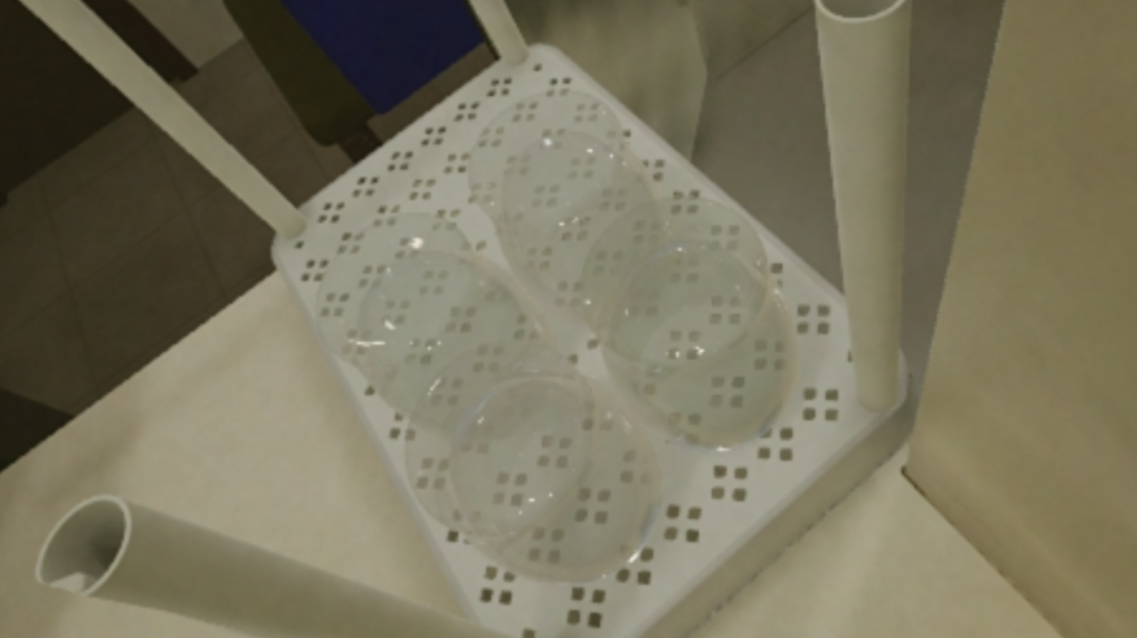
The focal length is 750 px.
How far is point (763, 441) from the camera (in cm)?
28.6
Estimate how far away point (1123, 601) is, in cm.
20.1
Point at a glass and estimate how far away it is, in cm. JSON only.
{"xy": [596, 494], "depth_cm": 22.9}
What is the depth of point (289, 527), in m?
0.36
